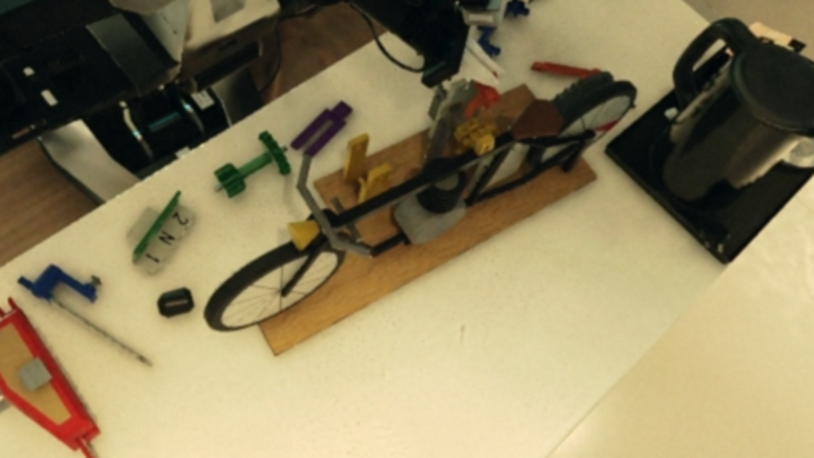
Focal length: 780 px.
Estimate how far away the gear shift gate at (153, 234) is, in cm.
94.6
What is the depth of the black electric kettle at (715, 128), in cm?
104.0
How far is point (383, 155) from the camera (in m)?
1.095
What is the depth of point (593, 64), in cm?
125.6
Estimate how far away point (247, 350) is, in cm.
94.4
